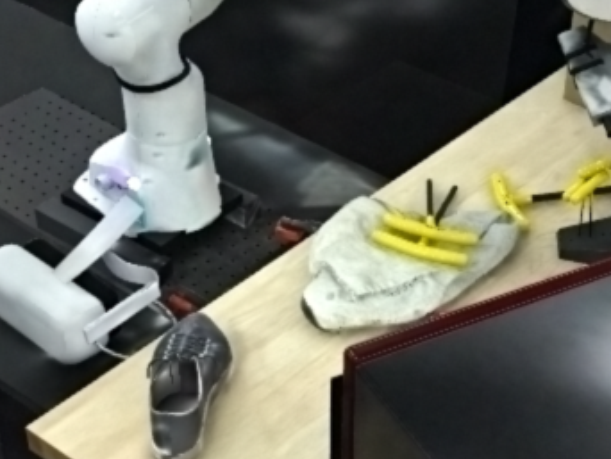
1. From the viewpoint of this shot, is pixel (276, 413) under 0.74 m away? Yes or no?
No.
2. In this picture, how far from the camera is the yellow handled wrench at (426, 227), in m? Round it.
1.9
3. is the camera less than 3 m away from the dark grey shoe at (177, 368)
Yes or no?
Yes.
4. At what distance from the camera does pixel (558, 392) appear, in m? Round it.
1.3
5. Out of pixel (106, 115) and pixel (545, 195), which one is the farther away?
pixel (106, 115)
